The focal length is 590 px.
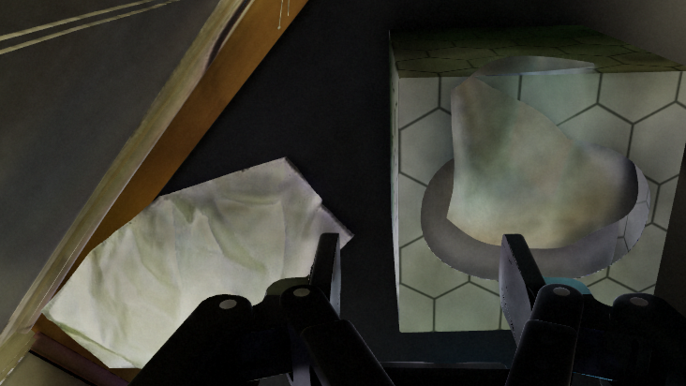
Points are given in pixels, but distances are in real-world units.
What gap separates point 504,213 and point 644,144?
0.198 ft

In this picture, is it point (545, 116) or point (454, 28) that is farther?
point (454, 28)

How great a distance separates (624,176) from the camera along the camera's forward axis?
0.23m

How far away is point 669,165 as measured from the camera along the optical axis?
220mm

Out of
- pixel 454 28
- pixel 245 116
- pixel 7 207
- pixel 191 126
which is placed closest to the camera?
pixel 454 28

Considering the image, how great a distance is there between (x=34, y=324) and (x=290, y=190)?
1083mm

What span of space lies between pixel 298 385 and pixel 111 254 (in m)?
0.28

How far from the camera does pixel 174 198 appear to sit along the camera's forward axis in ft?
1.22

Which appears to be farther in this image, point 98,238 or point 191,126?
point 98,238

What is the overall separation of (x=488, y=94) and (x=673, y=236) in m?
0.23

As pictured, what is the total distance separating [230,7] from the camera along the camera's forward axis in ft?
3.06

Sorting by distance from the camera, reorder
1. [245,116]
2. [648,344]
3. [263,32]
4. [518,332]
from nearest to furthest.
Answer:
[648,344] → [518,332] → [245,116] → [263,32]

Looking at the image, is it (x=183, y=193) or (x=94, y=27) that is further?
(x=94, y=27)

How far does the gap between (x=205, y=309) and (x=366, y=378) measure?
52 mm

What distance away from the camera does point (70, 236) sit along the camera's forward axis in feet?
3.49

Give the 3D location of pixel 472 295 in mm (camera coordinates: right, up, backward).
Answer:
(55, -44, -245)

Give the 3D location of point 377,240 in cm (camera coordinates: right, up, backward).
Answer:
(2.3, -3.1, -38.1)

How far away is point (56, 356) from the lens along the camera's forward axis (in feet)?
4.12

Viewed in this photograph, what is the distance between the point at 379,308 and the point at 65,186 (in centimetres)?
52.8

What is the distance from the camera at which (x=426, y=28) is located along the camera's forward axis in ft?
1.08

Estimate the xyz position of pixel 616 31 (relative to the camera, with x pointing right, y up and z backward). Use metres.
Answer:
(0.153, 0.090, -0.324)

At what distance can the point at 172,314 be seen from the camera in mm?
393

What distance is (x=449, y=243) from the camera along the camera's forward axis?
26.2 centimetres
